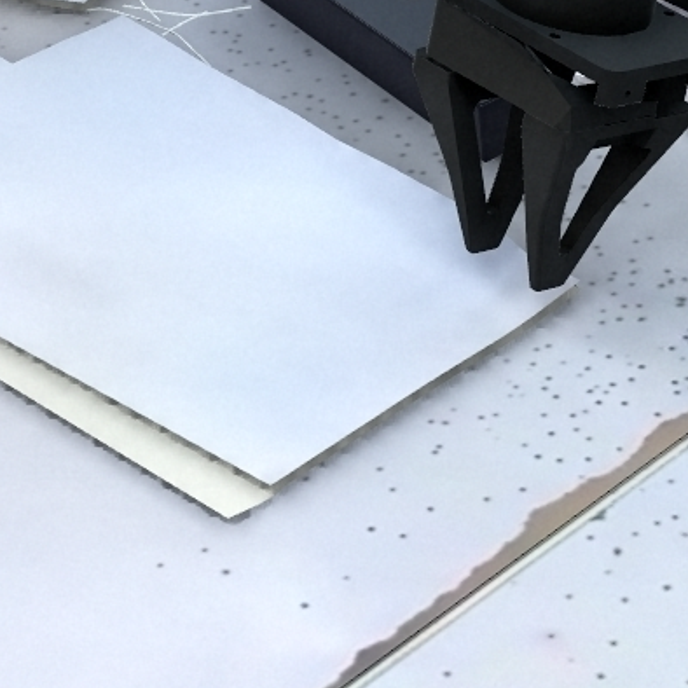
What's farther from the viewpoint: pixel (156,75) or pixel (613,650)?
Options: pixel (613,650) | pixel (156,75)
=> pixel (156,75)
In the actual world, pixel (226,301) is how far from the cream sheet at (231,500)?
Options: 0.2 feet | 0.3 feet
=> 0.3 feet
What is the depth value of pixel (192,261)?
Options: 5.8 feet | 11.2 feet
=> 5.8 feet
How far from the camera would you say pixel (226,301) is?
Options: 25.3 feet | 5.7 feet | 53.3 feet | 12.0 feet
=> 5.7 feet
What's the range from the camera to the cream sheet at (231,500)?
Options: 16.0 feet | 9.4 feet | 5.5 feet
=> 5.5 feet
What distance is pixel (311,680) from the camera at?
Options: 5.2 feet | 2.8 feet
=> 5.2 feet
